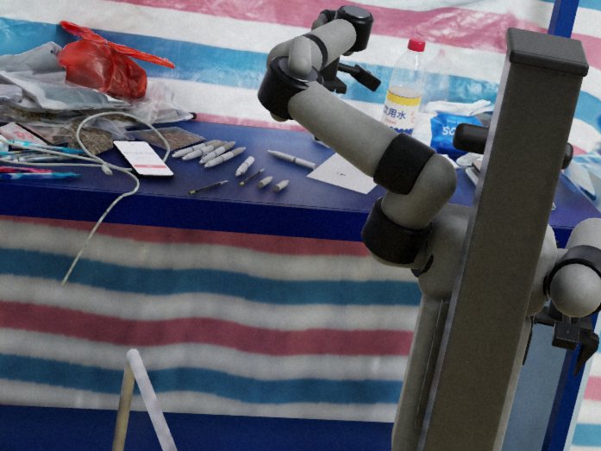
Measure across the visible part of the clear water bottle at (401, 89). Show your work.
Physical span ≈ 6.3 cm
Endpoints: (388, 86), (421, 94)
Span in the image = sqrt((421 - 388)^2 + (94 - 86)^2) = 34 px
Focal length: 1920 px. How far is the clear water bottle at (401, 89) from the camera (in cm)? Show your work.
Depth = focal length * physical span / span in the image = 1920 * 6.3 / 34 = 355.8 cm
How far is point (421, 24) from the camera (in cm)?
369.2
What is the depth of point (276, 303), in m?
3.83
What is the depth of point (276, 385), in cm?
391.1
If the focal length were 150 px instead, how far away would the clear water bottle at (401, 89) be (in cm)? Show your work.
Depth = focal length * physical span / span in the image = 150 * 6.3 / 34 = 27.8 cm
